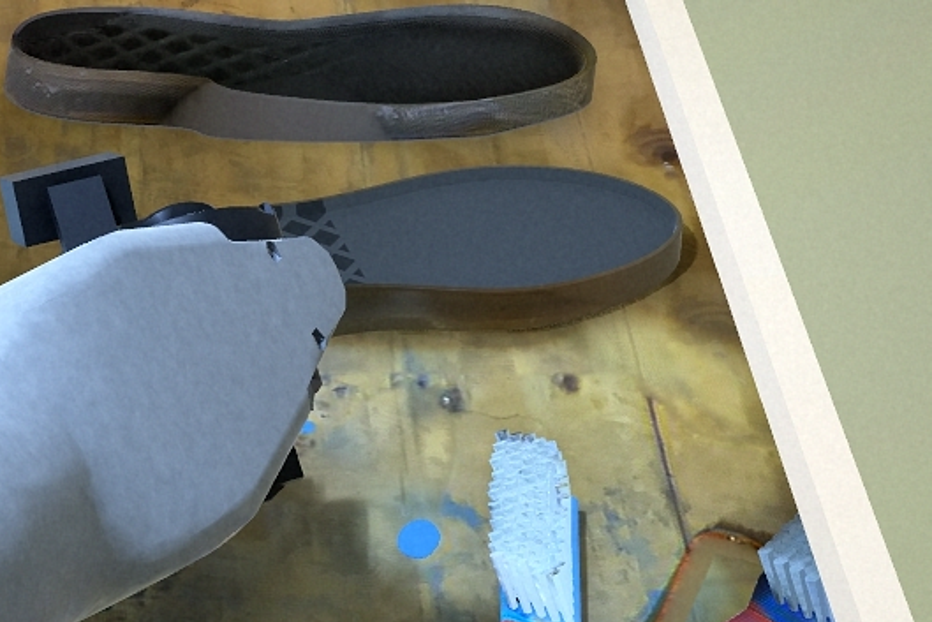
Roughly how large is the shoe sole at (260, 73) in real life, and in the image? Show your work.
Actual size: about 28.1 cm
Edges: (5, 76), (595, 71)
Size in pixels = sqrt((595 - 5)^2 + (76 - 71)^2) = 590 px
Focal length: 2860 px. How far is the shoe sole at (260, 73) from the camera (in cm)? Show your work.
Distance = focal length * actual size / size in pixels = 2860 * 28.1 / 590 = 136.2 cm
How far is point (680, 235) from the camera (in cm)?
125.2
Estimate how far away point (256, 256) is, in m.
0.853
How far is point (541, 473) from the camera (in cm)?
109.6
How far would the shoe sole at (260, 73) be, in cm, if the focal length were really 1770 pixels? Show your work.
Distance = focal length * actual size / size in pixels = 1770 * 28.1 / 590 = 84.3 cm
